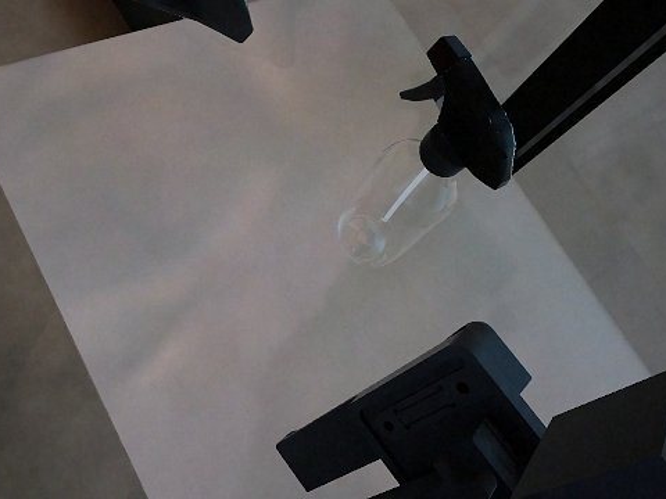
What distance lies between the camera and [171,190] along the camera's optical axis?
0.443 metres

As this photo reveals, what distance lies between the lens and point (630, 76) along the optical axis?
51.4 cm

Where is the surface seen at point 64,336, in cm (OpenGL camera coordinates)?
(-51.3, -16.6, -105.8)

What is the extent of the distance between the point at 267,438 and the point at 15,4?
4.351 feet

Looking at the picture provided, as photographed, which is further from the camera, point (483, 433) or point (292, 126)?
point (292, 126)

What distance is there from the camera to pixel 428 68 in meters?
0.576

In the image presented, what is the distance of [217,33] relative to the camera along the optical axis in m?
0.513

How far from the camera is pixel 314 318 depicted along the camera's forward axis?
44.1cm

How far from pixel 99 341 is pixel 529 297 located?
1.170ft

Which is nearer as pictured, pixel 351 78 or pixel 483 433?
pixel 483 433

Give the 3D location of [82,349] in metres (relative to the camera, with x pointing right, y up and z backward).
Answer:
(-0.171, -0.069, -0.380)

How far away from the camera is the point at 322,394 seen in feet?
1.383

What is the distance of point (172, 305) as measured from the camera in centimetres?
41.0

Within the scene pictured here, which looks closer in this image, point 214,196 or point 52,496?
point 214,196

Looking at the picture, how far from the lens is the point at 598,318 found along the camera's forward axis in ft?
1.727

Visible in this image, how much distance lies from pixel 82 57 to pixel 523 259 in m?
0.419

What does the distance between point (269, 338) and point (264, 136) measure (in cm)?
17.6
